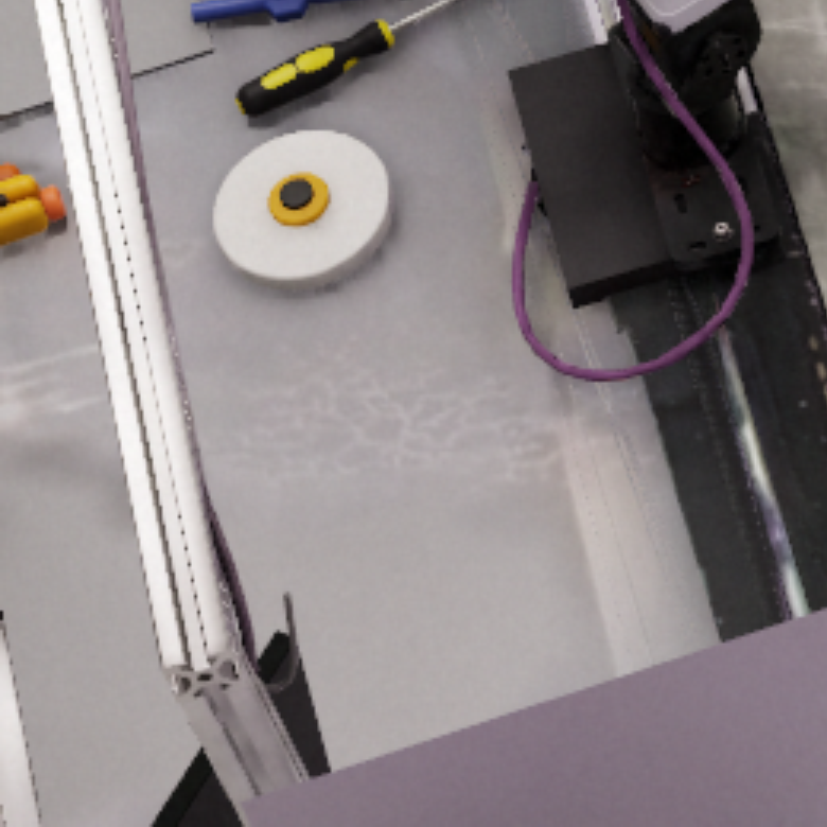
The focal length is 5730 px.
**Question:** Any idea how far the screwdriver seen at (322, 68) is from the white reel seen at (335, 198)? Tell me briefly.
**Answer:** Roughly 0.10 m.

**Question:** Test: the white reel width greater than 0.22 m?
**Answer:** No

